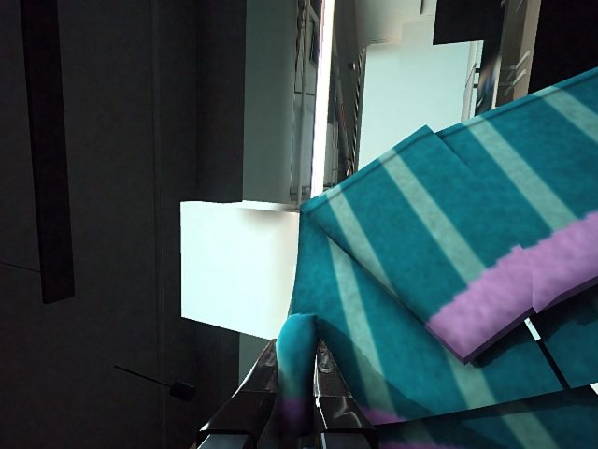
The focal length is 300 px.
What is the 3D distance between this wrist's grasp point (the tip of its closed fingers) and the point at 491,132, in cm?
10.6

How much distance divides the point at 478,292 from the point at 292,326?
0.058 meters

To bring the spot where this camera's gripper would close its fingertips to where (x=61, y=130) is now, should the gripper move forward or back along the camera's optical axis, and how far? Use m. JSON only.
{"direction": "forward", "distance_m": 1.147}

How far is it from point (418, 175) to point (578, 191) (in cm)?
4.6

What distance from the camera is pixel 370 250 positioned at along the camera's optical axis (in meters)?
0.107

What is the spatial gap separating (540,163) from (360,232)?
6.2 cm

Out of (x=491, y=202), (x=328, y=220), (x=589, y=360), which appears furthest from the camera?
(x=328, y=220)

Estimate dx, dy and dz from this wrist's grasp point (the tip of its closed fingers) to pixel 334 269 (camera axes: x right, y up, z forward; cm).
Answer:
(1.4, 2.9, 1.3)

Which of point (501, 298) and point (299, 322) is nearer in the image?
point (501, 298)

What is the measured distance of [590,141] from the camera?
8.9cm

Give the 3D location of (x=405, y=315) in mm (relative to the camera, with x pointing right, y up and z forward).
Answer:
(35, -29, 95)

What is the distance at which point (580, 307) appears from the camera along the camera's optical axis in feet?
0.246

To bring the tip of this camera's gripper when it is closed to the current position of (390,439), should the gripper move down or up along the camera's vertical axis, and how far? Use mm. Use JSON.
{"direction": "down", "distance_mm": 18}

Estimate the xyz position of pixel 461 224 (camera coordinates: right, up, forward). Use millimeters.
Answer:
(52, 0, 92)

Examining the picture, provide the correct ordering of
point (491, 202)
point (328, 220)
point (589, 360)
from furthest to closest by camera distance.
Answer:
point (328, 220) > point (491, 202) > point (589, 360)

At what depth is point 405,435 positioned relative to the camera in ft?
0.286

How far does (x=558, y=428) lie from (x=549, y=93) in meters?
0.108

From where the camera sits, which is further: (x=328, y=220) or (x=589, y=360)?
(x=328, y=220)

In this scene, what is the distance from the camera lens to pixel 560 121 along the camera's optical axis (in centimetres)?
9.7

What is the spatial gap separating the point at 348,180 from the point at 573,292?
0.082 m

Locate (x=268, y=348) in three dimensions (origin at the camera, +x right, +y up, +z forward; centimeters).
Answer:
(-0.9, -3.9, 9.6)

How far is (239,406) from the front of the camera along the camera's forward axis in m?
0.077

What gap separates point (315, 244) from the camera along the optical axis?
12.7cm

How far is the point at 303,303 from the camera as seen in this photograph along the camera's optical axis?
0.381 feet

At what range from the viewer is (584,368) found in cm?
7.0

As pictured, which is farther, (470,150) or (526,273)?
(470,150)

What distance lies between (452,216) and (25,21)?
63.32 inches
